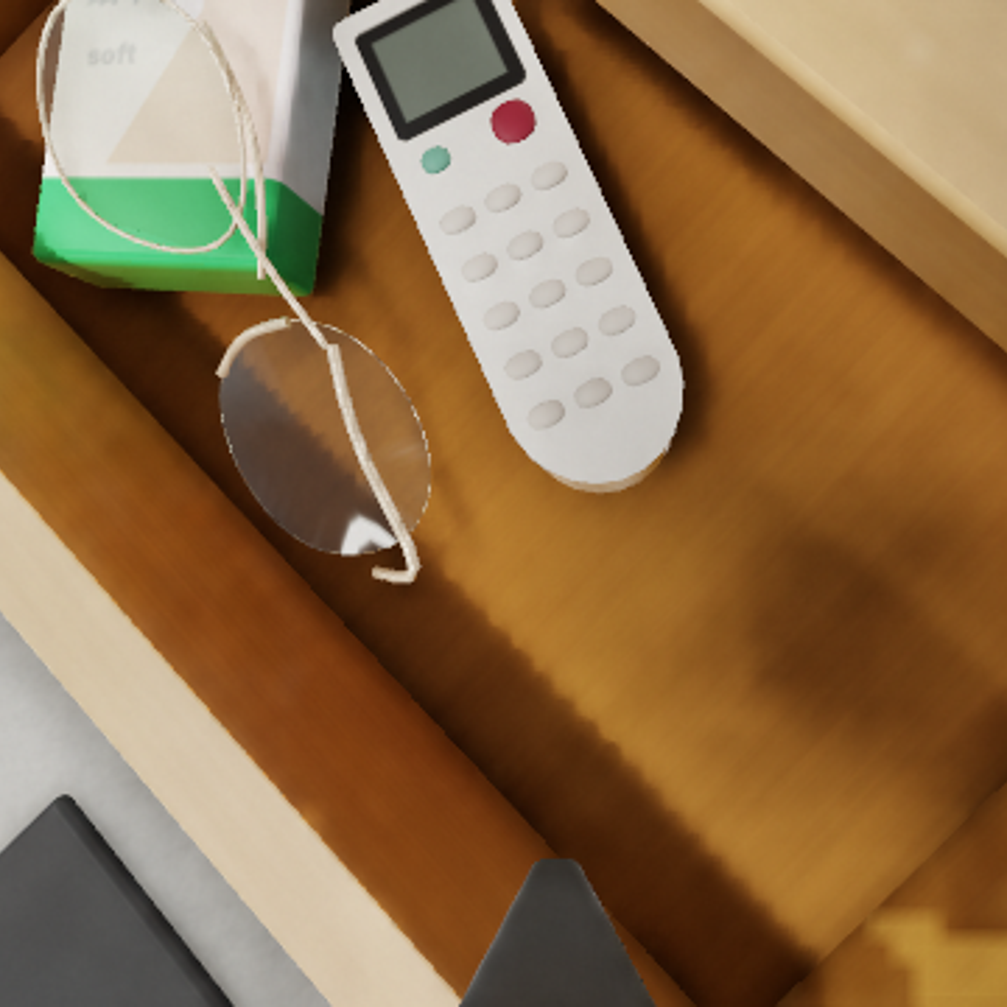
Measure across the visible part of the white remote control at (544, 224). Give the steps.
Physical span ≈ 3.9 cm
Edges: (439, 274), (604, 197)
Span in the image = sqrt((604 - 439)^2 + (274 - 197)^2) = 182 px
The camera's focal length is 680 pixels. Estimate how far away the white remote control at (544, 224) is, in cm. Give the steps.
Distance = focal length * physical span / span in the image = 680 * 3.9 / 182 = 14.6 cm
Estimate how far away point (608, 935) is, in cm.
5.5
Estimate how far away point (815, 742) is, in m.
0.16
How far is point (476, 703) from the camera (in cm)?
16.7
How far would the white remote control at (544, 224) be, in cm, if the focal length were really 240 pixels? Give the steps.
Distance = focal length * physical span / span in the image = 240 * 3.9 / 182 = 5.1 cm
